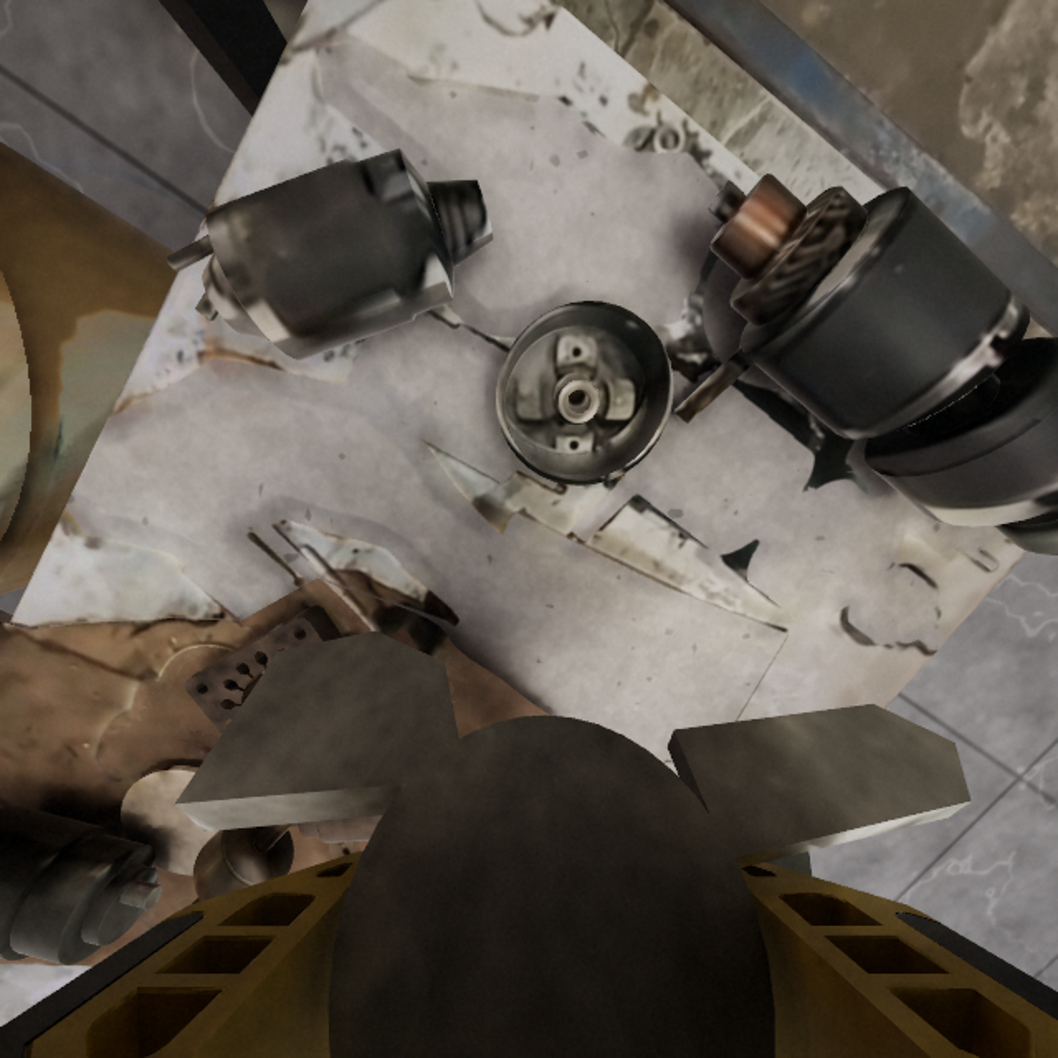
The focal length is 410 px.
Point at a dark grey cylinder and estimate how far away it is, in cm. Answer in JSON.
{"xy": [281, 248], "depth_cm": 12.9}
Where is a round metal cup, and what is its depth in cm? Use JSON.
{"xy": [557, 371], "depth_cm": 18.2}
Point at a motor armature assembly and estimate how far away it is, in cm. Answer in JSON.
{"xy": [875, 283], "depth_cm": 12.4}
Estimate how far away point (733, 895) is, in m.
0.073
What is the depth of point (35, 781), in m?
0.217
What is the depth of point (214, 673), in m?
0.191
